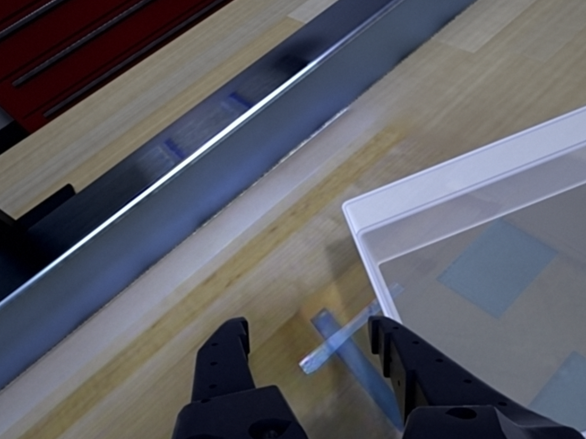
Of the spot at pixel column 171, row 68 and the spot at pixel column 476, row 50, the more remote from the camera is the spot at pixel column 171, row 68.
Of the spot at pixel column 147, row 324 and the spot at pixel column 137, row 99, the one nearer the lens is the spot at pixel column 147, row 324.
The spot at pixel column 476, row 96 lies at roughly 29 cm from the camera.
With the spot at pixel column 282, row 265 set to zero depth, the spot at pixel column 244, row 176 sits at 4 cm.
